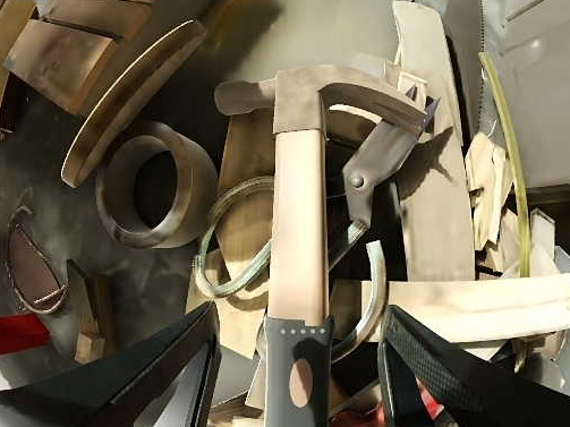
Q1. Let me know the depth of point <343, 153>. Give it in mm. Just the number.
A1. 197

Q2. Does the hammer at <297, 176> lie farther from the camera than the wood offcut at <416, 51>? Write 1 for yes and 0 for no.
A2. 0

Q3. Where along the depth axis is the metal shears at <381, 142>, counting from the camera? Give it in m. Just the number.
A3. 0.169

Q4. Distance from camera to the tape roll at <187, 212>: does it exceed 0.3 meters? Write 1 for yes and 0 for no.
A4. 0

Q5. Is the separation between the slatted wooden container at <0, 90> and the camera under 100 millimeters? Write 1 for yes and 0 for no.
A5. 0

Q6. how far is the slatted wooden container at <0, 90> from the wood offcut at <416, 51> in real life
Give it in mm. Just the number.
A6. 511

